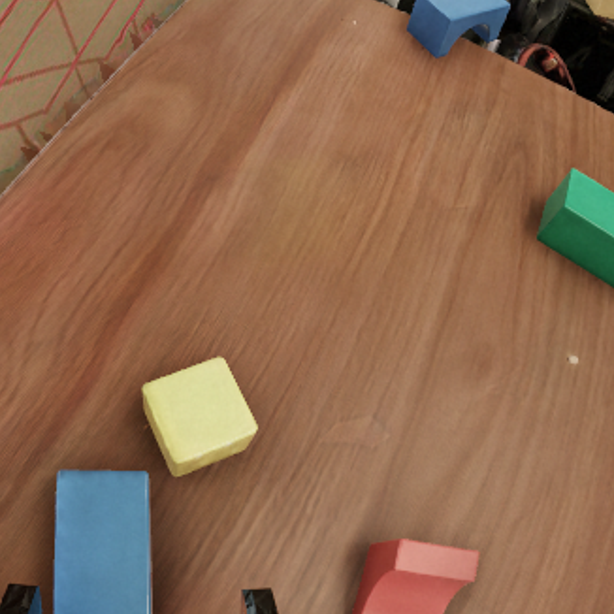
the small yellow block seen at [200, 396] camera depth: 7.4 inches
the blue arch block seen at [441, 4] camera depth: 12.2 inches
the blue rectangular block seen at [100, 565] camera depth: 6.3 inches
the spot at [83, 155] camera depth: 10.0 inches
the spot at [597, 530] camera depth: 9.0 inches
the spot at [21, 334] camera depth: 8.3 inches
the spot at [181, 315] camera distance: 9.1 inches
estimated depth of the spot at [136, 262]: 9.3 inches
